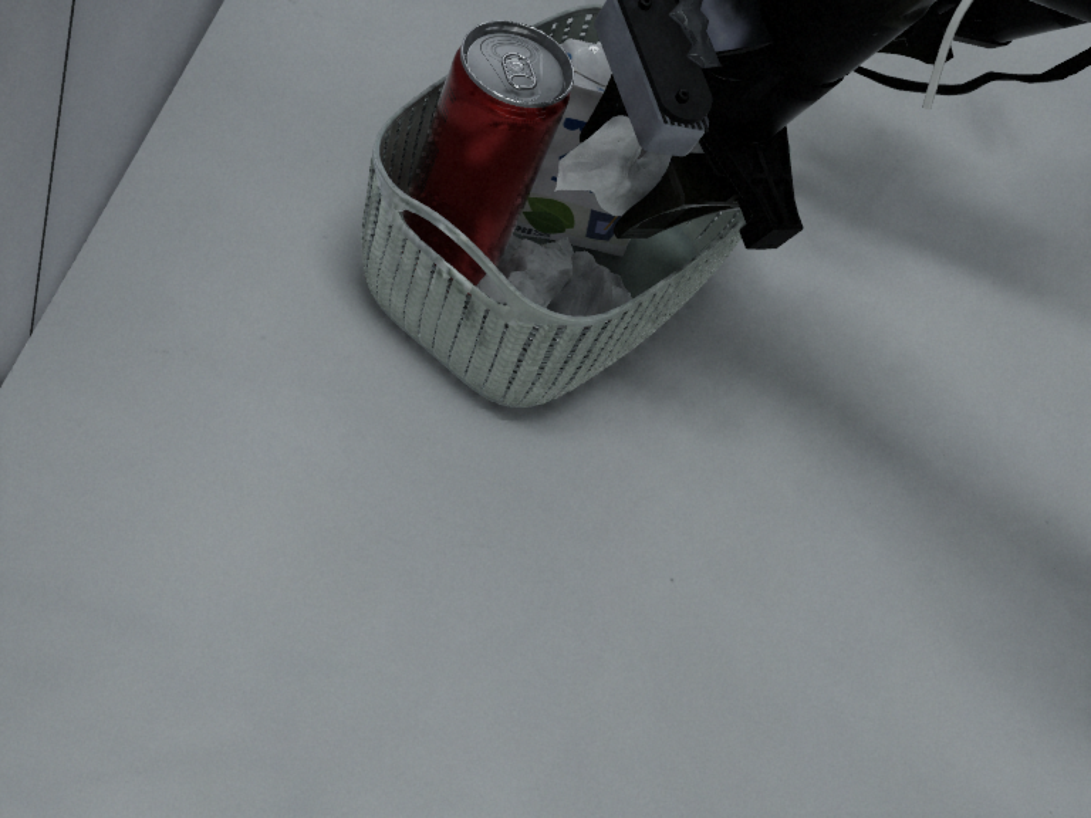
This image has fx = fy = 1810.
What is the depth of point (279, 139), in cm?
96.4
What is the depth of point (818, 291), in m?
1.02
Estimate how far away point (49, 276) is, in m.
0.84
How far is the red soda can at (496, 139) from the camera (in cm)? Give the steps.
Actual size: about 5.5 cm
Edge pixels: (434, 113), (543, 159)
Apparent size = sqrt((543 - 434)^2 + (159 - 113)^2) = 118 px
Distance from the camera = focal length * actual size / apparent size = 1810 * 5.5 / 118 = 84.4 cm
